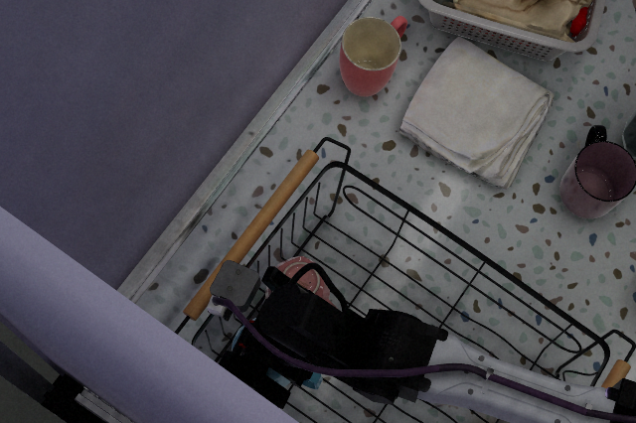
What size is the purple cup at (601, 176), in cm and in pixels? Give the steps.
True size ≈ 11.3 cm
Edge pixels: (579, 216), (619, 145)
Size in the image = sqrt((619 - 579)^2 + (216 - 145)^2) = 81 px
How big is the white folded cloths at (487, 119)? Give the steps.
True size ≈ 18.0 cm
Edge pixels: (422, 82), (531, 144)
Size in the image = sqrt((531 - 422)^2 + (144 - 82)^2) = 125 px
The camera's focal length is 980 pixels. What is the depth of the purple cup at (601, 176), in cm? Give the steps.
Distance = focal length * true size / size in the image = 980 * 11.3 / 81 = 136.7 cm
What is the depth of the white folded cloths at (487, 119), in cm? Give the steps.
Distance = focal length * true size / size in the image = 980 * 18.0 / 125 = 141.1 cm
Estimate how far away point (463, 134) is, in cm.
138.3
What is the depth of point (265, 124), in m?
1.403
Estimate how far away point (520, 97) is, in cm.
140.3
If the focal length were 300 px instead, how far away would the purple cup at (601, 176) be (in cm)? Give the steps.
Distance = focal length * true size / size in the image = 300 * 11.3 / 81 = 41.9 cm
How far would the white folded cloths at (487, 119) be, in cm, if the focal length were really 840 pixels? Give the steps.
Distance = focal length * true size / size in the image = 840 * 18.0 / 125 = 121.0 cm
